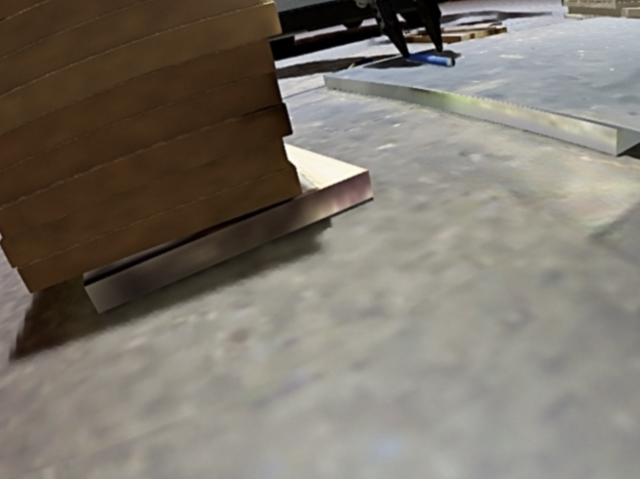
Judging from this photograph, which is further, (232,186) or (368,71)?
(368,71)

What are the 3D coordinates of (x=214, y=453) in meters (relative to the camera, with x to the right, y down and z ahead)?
(-0.022, 0.045, 0.084)

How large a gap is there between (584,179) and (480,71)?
6.97 inches

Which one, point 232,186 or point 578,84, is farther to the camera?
point 578,84

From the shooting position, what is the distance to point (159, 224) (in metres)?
0.147

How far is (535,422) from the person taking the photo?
0.072 m

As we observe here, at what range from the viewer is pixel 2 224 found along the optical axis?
0.125 metres

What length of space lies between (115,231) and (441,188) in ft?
0.405

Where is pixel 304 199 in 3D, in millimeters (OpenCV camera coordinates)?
(-6, -15, 161)

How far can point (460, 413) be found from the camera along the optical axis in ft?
0.261

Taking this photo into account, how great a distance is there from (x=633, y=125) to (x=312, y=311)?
0.155 metres

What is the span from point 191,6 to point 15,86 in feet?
0.210

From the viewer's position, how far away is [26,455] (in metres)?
0.087

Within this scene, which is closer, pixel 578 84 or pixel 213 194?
pixel 213 194

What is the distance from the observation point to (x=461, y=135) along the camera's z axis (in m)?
0.216

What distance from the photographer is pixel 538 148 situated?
0.181 m

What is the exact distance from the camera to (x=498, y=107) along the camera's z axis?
0.214 metres
